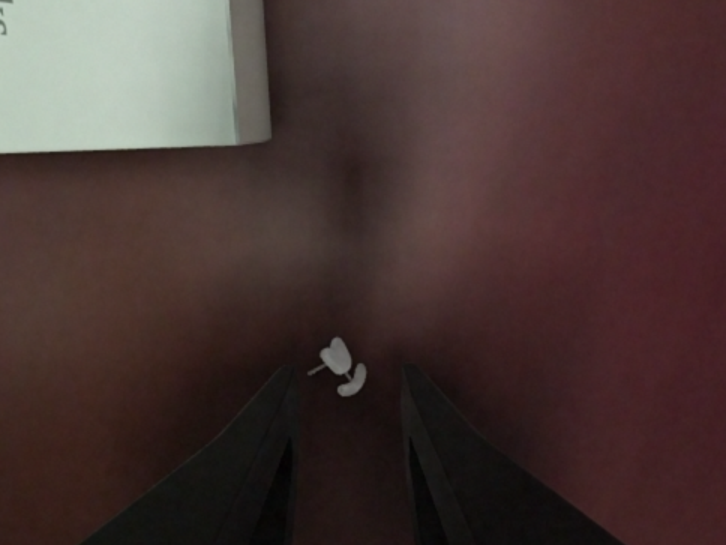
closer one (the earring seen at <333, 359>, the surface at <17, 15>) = The surface at <17, 15>.
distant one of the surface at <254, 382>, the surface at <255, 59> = The surface at <254, 382>.
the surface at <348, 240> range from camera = 12.3 cm.
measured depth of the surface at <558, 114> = 11.6 cm.
